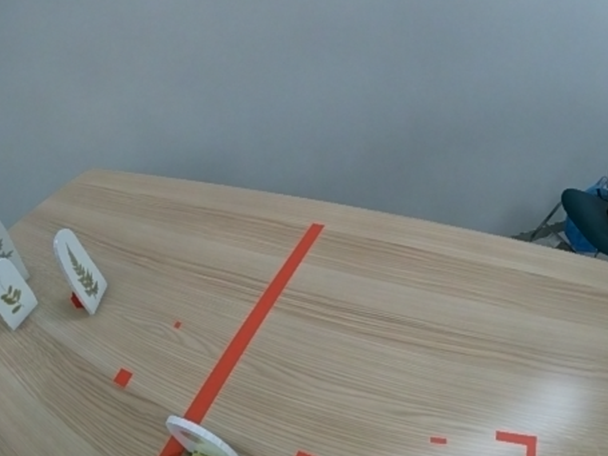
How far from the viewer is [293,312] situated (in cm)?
40.8

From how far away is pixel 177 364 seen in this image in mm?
357

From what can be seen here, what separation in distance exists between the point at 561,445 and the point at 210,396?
1.143 ft

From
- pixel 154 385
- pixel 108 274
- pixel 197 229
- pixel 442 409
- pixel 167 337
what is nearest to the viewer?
pixel 442 409

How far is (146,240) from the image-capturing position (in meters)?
0.547

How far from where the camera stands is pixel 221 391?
0.329 m

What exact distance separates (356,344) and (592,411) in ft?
0.891

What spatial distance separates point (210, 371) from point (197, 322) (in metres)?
0.072

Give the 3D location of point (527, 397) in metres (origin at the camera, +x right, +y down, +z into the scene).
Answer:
(0.220, 0.168, 0.283)

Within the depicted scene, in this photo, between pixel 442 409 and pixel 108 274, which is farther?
pixel 108 274

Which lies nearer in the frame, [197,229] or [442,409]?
[442,409]

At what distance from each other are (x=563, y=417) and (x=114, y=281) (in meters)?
0.582

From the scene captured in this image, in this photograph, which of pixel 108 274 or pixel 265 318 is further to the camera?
pixel 108 274

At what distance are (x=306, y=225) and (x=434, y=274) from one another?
0.205m

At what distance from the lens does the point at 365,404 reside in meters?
0.306

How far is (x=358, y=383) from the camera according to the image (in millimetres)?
326

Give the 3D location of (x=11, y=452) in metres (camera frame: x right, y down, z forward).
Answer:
(-0.336, 0.234, 0.254)

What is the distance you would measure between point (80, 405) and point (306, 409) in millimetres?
250

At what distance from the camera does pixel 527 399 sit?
28.2 cm

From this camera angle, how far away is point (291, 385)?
1.082ft

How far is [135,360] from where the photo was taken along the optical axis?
1.187 feet

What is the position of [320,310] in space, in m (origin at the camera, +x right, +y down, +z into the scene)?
(0.018, 0.095, 0.407)

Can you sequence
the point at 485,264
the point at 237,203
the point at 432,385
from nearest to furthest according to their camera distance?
the point at 432,385, the point at 485,264, the point at 237,203
